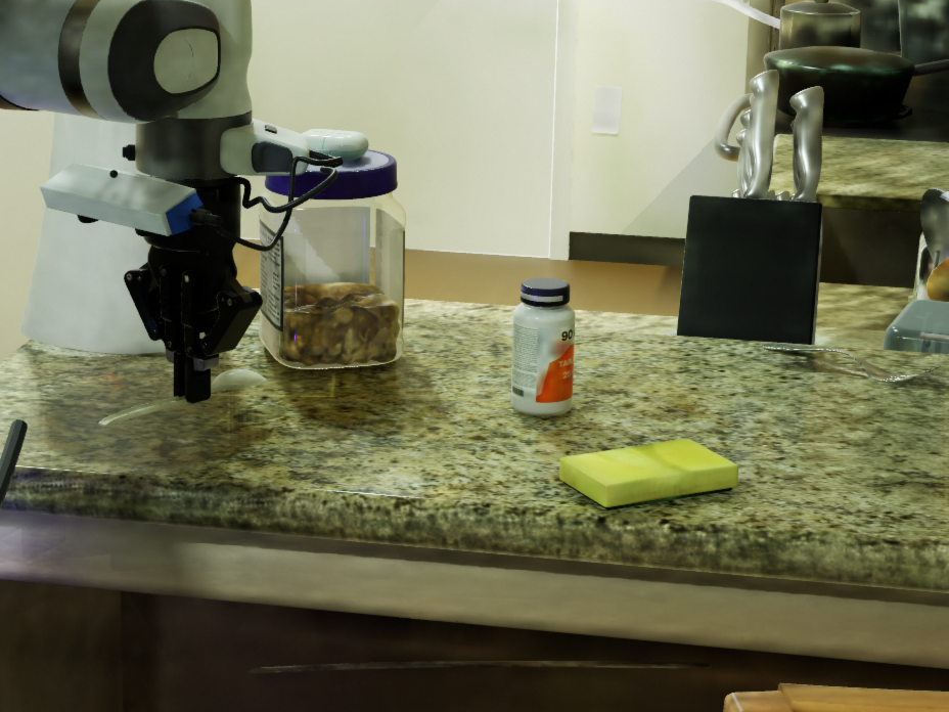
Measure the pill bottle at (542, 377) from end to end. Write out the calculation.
Physical size ≈ 9.0 cm
Edges: (541, 416), (544, 307)
Size in the image = √((544 − 541)² + (416 − 307)²) = 109 px
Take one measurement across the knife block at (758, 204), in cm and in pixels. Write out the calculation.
Physical size ≈ 12.5 cm
Edges: (689, 199), (821, 210)
Size in the image = √((821 − 689)² + (210 − 199)²) = 132 px
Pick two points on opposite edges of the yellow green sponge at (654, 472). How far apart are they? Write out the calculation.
Physical size ≈ 12.3 cm
Edges: (569, 486), (732, 461)
Size in the image = √((732 − 569)² + (486 − 461)²) = 165 px
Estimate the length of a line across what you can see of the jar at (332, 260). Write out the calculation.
Physical size ≈ 14.6 cm
Edges: (331, 368), (333, 199)
Size in the image = √((333 − 331)² + (368 − 199)²) = 169 px
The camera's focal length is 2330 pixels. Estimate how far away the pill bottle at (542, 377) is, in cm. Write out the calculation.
Distance = focal length × physical size ÷ size in the image = 2330 × 9.0 ÷ 109 = 192.4 cm
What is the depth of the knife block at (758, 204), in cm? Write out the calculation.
Distance = focal length × physical size ÷ size in the image = 2330 × 12.5 ÷ 132 = 220.6 cm
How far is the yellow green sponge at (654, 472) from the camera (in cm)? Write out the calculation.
Distance = focal length × physical size ÷ size in the image = 2330 × 12.3 ÷ 165 = 173.7 cm
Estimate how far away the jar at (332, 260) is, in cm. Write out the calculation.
Distance = focal length × physical size ÷ size in the image = 2330 × 14.6 ÷ 169 = 201.3 cm
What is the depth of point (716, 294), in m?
2.19
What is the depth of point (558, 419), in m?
1.89
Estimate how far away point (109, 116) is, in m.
1.65
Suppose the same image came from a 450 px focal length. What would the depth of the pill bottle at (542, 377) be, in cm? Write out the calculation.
Distance = focal length × physical size ÷ size in the image = 450 × 9.0 ÷ 109 = 37.2 cm
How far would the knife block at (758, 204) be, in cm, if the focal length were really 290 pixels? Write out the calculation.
Distance = focal length × physical size ÷ size in the image = 290 × 12.5 ÷ 132 = 27.5 cm
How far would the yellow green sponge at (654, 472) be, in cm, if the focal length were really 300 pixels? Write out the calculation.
Distance = focal length × physical size ÷ size in the image = 300 × 12.3 ÷ 165 = 22.4 cm
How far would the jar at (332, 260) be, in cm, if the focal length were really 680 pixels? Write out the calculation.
Distance = focal length × physical size ÷ size in the image = 680 × 14.6 ÷ 169 = 58.7 cm
